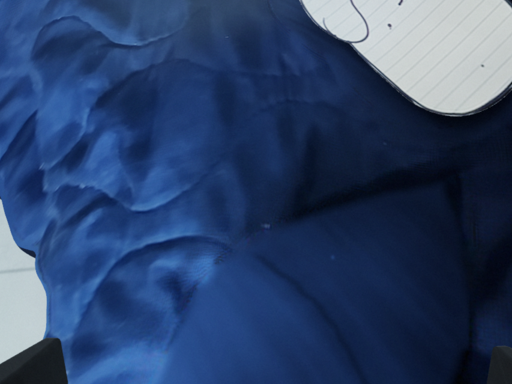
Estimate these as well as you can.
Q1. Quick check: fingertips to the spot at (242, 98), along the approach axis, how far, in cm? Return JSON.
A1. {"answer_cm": 14.8}

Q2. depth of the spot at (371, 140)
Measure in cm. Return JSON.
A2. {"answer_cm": 23.9}

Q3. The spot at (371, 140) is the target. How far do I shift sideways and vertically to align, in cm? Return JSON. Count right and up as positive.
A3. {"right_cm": 4.5, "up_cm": 0.1}

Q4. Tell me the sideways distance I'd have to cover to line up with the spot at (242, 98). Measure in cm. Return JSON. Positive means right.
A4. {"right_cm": -1.6}

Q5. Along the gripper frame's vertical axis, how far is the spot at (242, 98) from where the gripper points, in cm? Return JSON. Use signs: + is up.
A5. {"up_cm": 1.9}

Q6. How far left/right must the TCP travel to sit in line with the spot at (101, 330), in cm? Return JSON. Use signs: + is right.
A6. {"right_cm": -8.1}

